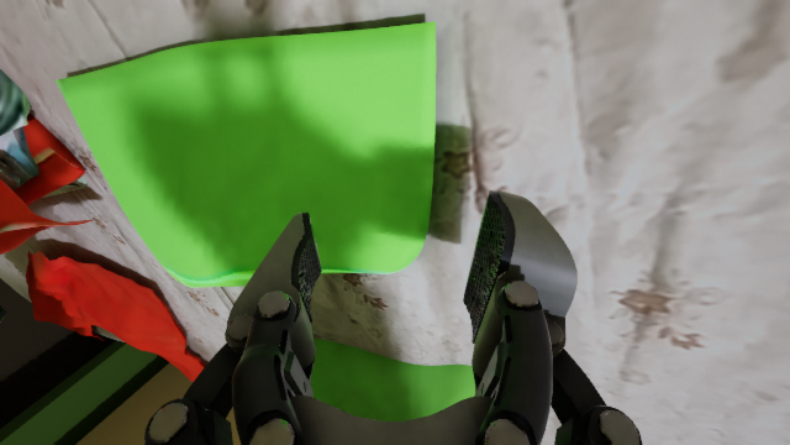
Q: Find: distance between gripper tips and the surface at x=48, y=186. Tell me briefly.
A: About 32.9 centimetres straight-line.
Q: Operator question: is the surface at x=345, y=187 on the right of the gripper?
A: No
Q: how far away is the surface at x=345, y=187 from the camera in this shot
Tell me briefly.
A: Close to 16.2 centimetres.
Q: Align with the surface at x=364, y=105: left or right? Tell me briefly.
A: Looks like left.
Q: How much does the wrist need to advance for the fingertips to be even with the surface at x=364, y=105? Tell me briefly.
A: Approx. 3.0 centimetres.
